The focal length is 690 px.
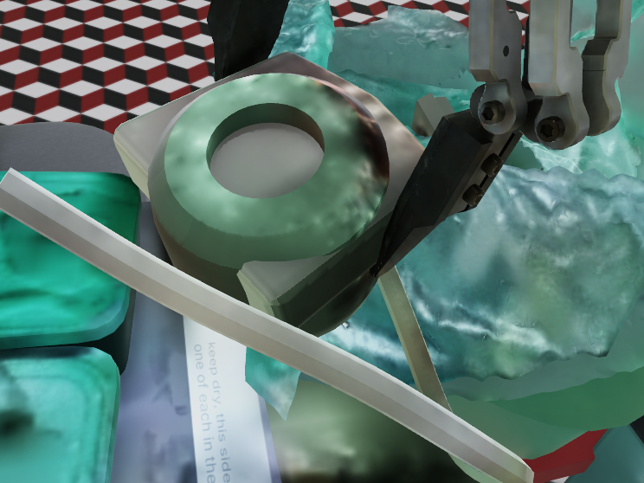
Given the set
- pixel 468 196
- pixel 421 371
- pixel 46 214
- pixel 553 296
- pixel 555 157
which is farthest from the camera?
pixel 555 157

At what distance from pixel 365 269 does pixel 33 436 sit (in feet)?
0.718

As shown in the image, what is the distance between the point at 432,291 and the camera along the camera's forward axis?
0.331 m

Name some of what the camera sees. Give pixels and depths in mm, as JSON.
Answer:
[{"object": "motor stator", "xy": [262, 256], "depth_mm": 176}]

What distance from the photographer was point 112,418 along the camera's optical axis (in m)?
0.340

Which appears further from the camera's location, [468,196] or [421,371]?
[421,371]

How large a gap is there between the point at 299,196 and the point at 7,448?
0.230m

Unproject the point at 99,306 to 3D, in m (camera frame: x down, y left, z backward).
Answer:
(0.036, 0.121, -0.374)

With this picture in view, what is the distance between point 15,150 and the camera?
110.1 centimetres

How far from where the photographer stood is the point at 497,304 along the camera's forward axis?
321 mm

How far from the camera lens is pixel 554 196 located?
0.311 m

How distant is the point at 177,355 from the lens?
44.5 centimetres

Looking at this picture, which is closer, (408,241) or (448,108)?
(408,241)

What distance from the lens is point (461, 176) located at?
0.541ft

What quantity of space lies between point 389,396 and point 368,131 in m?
0.083

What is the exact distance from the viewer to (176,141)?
0.193 meters

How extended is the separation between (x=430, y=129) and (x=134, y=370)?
0.789 feet

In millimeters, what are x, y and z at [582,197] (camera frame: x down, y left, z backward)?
(-20, -117, -306)
